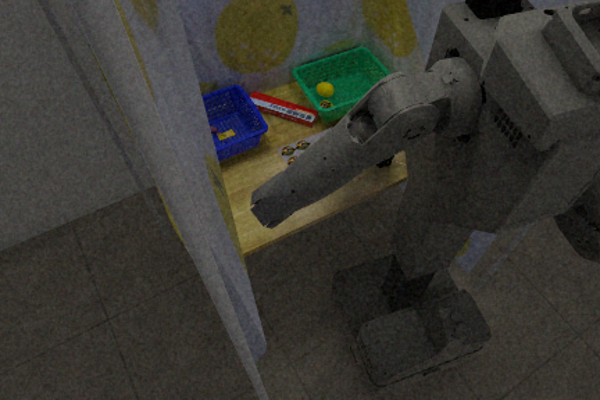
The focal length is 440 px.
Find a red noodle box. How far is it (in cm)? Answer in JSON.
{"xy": [284, 113], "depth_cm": 169.2}
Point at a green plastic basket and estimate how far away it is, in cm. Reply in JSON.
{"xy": [345, 86], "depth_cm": 183.3}
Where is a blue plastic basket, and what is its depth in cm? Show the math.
Pixel: (242, 124)
Edges: (222, 89), (246, 151)
Size in pixels = √((246 - 222)² + (151 - 89)²) = 66 px
Real size ≈ 25.4 cm
Distance = focal length × real size / size in pixels = 440 × 25.4 / 66 = 169.3 cm
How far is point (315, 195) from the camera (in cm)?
96.5
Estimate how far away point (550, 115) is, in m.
0.623
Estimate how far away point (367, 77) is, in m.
1.857
